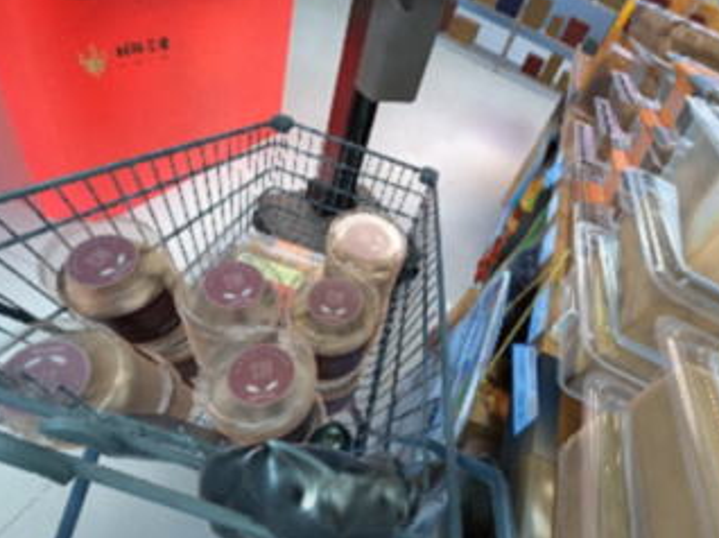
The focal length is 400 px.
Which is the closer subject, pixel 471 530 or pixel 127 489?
pixel 127 489

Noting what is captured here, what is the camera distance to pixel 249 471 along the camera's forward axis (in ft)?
0.771

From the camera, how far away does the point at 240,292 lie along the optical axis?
0.490 meters

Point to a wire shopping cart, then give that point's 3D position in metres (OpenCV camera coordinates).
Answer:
[272, 478], at (-0.043, 0.113, 0.223)

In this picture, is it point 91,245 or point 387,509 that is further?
point 91,245

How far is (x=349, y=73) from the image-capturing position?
1.182m

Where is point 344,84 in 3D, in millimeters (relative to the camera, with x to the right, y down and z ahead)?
(-24, -543, 1214)

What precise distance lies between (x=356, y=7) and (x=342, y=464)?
3.848 ft

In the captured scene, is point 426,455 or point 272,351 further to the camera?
point 272,351

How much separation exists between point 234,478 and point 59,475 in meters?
0.081

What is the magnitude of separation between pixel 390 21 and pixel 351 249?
0.688m

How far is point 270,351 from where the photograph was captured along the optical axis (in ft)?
1.465

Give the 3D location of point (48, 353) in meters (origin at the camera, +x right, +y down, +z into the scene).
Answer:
(-0.267, 0.077, 0.407)

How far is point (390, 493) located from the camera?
23.0 centimetres

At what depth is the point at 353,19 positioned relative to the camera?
1108mm

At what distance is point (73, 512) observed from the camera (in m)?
0.714

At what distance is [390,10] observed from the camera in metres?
0.935

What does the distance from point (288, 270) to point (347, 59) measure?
73.6 centimetres
